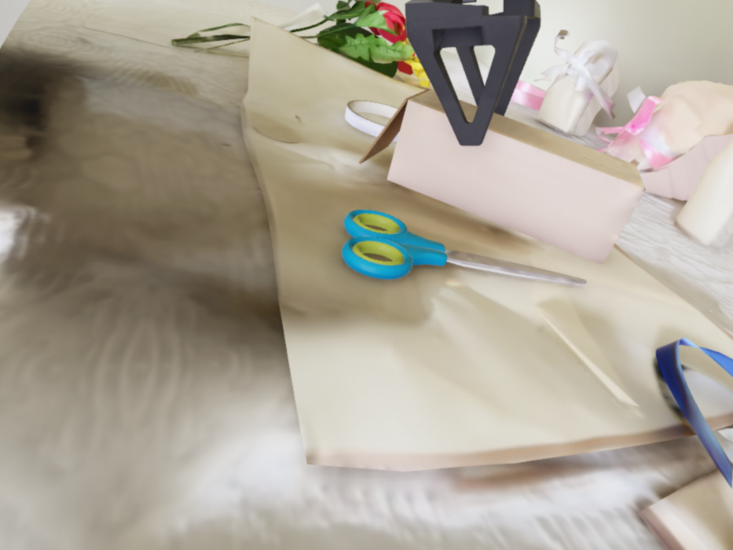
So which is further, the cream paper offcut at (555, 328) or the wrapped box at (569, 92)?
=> the wrapped box
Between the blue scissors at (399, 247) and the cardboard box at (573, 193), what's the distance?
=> 13.8 cm
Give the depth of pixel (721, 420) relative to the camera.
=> 20.7 cm
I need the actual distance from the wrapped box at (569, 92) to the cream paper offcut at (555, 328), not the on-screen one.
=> 55.4 cm
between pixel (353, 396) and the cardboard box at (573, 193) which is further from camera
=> the cardboard box at (573, 193)
